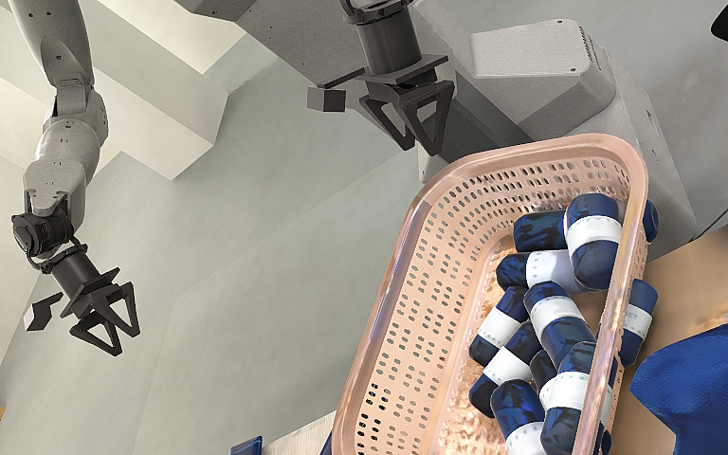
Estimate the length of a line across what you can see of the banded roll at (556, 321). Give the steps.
Physical span: about 4.5 cm
Endpoints: (536, 333), (578, 309)
Apparent span = sqrt((578 - 536)^2 + (333 - 309)^2) = 48 px
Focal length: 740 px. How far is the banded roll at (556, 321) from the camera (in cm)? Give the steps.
Distance = focal length * physical span / apparent span = 740 * 4.5 / 48 = 69.4 cm
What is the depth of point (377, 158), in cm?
274.4
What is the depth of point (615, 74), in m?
1.640
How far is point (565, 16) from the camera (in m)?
2.314
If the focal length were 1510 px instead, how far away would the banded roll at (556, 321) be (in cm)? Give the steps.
Distance = focal length * physical span / apparent span = 1510 * 4.5 / 48 = 141.6 cm
